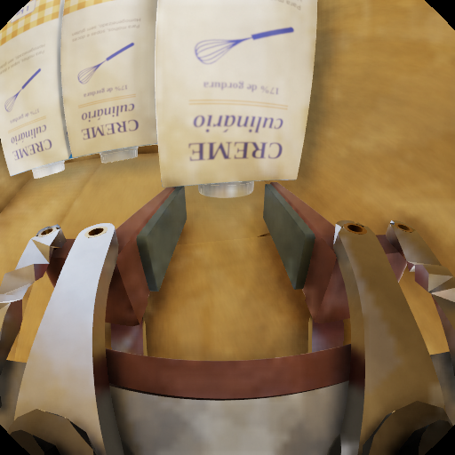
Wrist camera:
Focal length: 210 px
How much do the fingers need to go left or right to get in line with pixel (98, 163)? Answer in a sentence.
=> The left-right offset of pixel (98, 163) with respect to the end effector is 13.8 cm left.
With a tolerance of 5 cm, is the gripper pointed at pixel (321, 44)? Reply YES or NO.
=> NO
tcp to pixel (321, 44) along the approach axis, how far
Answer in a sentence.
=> Counting only the direction the gripper points, pixel (321, 44) is ahead of the jaw tips by 0.5 cm.
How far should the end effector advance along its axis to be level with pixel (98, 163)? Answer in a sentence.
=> Moving straight along its axis, the tool tip reaches the level of pixel (98, 163) after 9.7 cm.
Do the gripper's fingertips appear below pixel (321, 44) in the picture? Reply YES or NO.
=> YES.
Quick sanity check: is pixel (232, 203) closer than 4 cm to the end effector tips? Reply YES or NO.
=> YES
